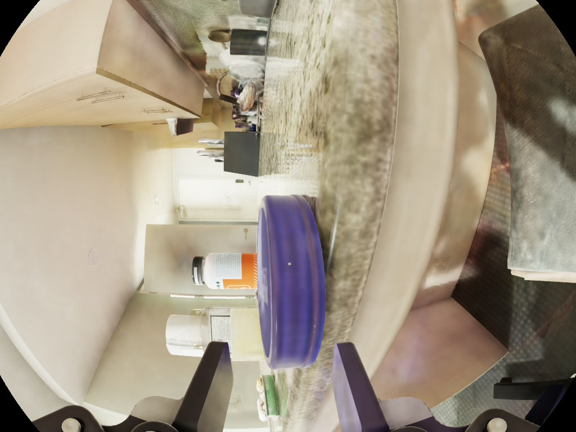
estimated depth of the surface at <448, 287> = 87.1 cm.
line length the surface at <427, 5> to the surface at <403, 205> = 13.6 cm.
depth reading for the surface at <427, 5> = 7.9 cm.
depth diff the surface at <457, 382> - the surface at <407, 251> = 31.9 cm.
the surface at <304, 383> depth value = 14.2 cm.
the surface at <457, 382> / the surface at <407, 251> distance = 77.9 cm.
